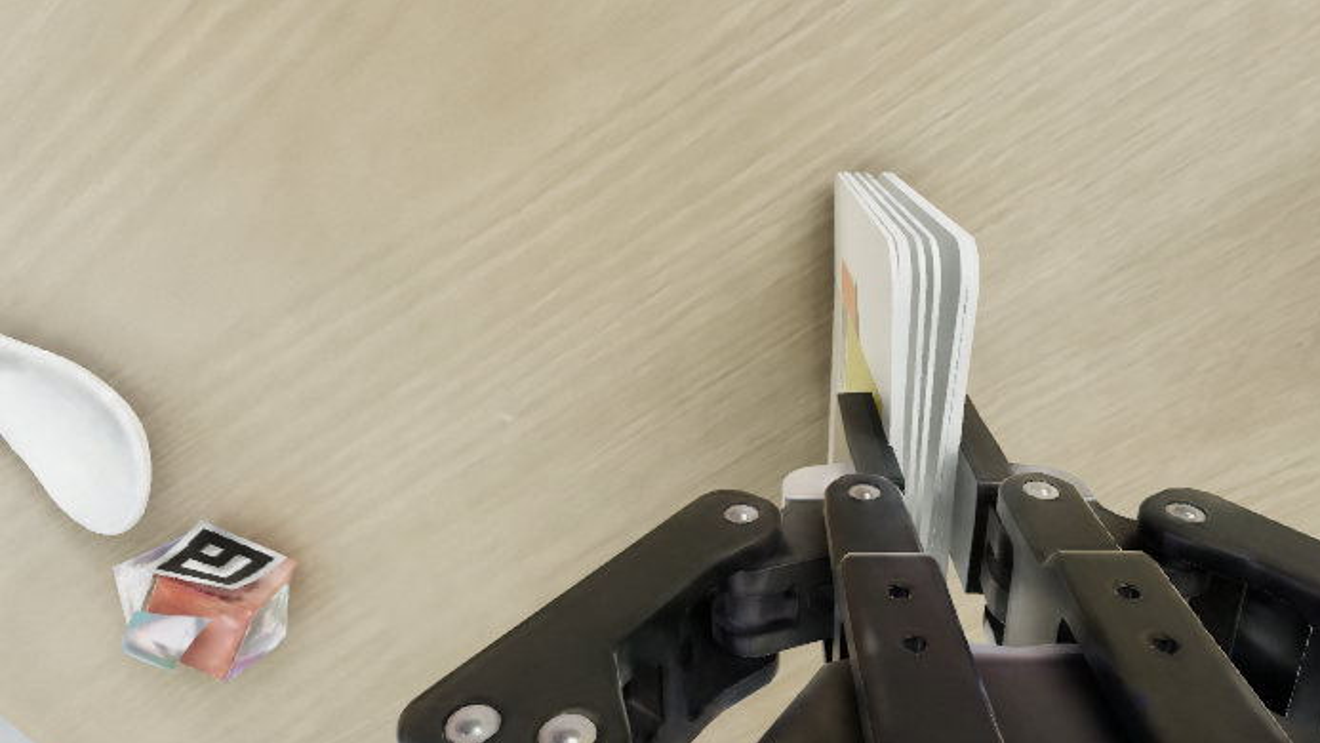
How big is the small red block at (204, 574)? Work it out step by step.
Actual size ≈ 4.1 cm
Opposite edges: (186, 664), (215, 526)
Apparent size = sqrt((215 - 186)^2 + (664 - 526)^2) = 141 px
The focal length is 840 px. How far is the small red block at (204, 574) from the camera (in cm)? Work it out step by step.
Distance = focal length * actual size / apparent size = 840 * 4.1 / 141 = 24.4 cm
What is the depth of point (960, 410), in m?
0.142
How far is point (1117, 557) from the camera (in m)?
0.100
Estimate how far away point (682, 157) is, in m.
0.227
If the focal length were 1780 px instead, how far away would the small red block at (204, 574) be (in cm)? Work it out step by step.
Distance = focal length * actual size / apparent size = 1780 * 4.1 / 141 = 51.8 cm
